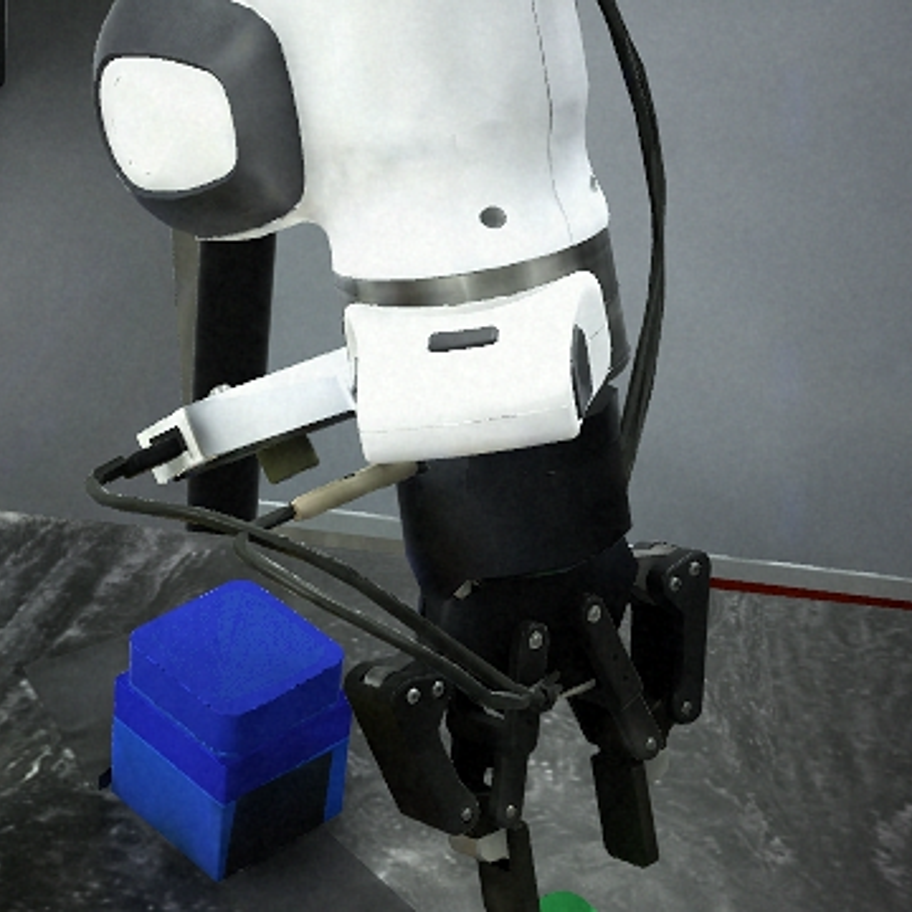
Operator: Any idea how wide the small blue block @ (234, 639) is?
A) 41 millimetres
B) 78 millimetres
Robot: B) 78 millimetres
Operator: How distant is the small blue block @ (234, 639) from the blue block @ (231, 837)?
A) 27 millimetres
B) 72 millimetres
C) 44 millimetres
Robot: B) 72 millimetres
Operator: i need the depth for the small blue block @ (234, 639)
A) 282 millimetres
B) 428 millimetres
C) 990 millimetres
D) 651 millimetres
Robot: C) 990 millimetres
